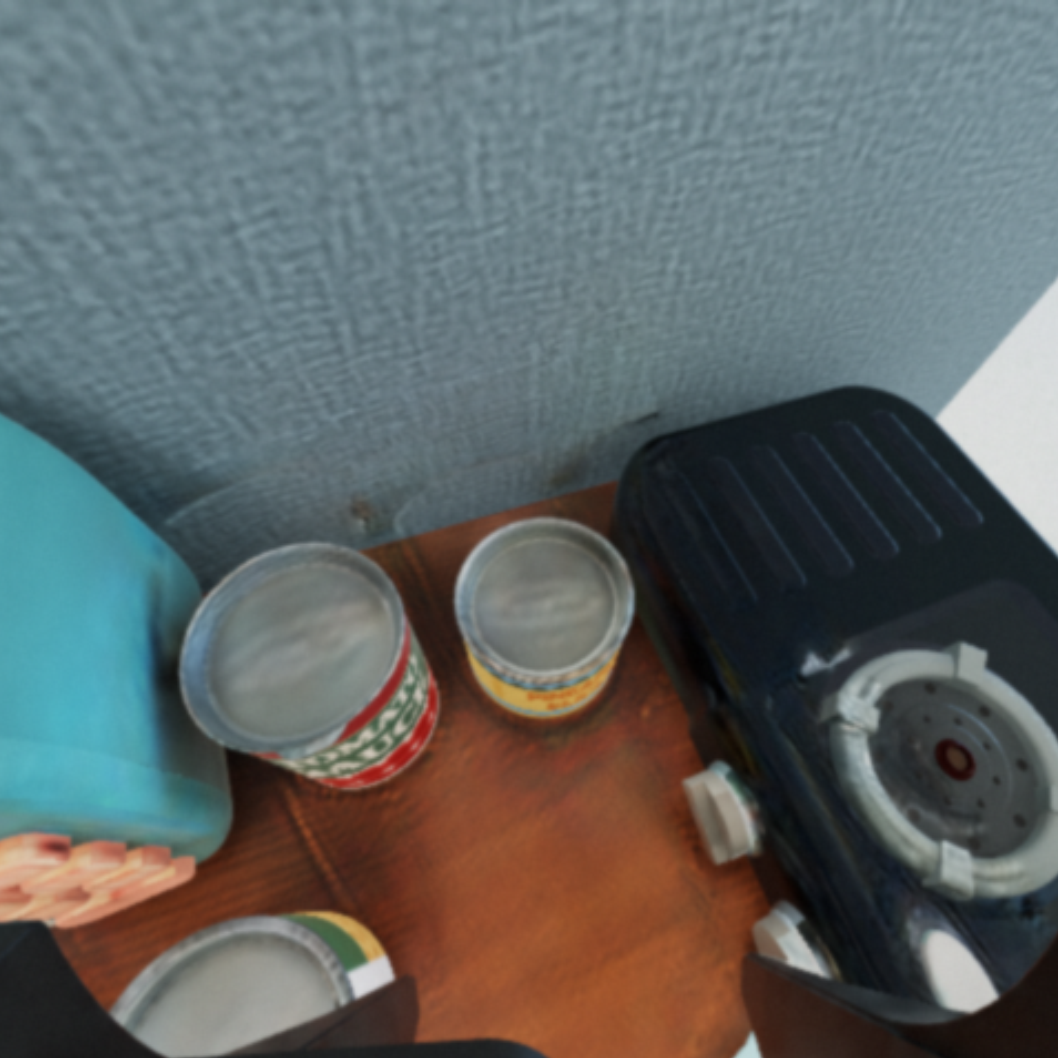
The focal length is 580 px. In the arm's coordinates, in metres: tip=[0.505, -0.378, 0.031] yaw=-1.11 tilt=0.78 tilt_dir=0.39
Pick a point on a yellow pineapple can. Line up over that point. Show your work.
Yellow pineapple can: at (560, 580)
Where the gripper would land: (561, 949)
Gap right in the picture ≈ 0.003 m
Gap up in the picture ≈ 0.120 m
Picture right, in the arm's axes = (cos(yaw), sin(yaw)) = (cos(-1.11), sin(-1.11)) = (0.445, -0.896)
Picture up, in the arm's axes = (-sin(yaw), cos(yaw)) = (0.896, 0.445)
Move = gap right · picture right + gap up · picture up = 0.003 · (0.445, -0.896) + 0.120 · (0.896, 0.445) = (0.109, 0.051) m
Target = tip + move = (0.505, -0.378) + (0.109, 0.051) = (0.614, -0.327) m
Distance to move = √(0.109² + 0.051²) = 0.120 m
Already lined up (within 0.02 m)? 0.120 ≥ 0.02, so no
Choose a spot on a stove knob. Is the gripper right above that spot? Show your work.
Stove knob: at (719, 817)
Where the gripper would land: (561, 949)
Gap right in the picture ≈ 0.056 m
Gap up in the picture ≈ 0.036 m
Picture right, in the arm's axes = (cos(yaw), sin(yaw)) = (cos(-1.11), sin(-1.11)) = (0.445, -0.896)
Picture up, in the arm's axes = (-sin(yaw), cos(yaw)) = (0.896, 0.445)
Move = gap right · picture right + gap up · picture up = 0.056 · (0.445, -0.896) + 0.036 · (0.896, 0.445) = (0.057, -0.034) m
Target = tip + move = (0.505, -0.378) + (0.057, -0.034) = (0.562, -0.412) m
Distance to move = √(0.057² + (-0.034)²) = 0.066 m
Lined up (within 0.02 m)? 0.066 ≥ 0.02, so no
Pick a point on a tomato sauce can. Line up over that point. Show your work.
Tomato sauce can: at (338, 668)
Where the gripper would land: (561, 949)
Gap right in the picture ≈ -0.067 m
Gap up in the picture ≈ 0.078 m
Picture right, in the arm's axes = (cos(yaw), sin(yaw)) = (cos(-1.11), sin(-1.11)) = (0.445, -0.896)
Picture up, in the arm's axes = (-sin(yaw), cos(yaw)) = (0.896, 0.445)
Move = gap right · picture right + gap up · picture up = -0.067 · (0.445, -0.896) + 0.078 · (0.896, 0.445) = (0.040, 0.095) m
Target = tip + move = (0.505, -0.378) + (0.040, 0.095) = (0.545, -0.283) m
Distance to move = √(0.040² + 0.095²) = 0.103 m
Already lined up (within 0.02 m)? 0.103 ≥ 0.02, so no
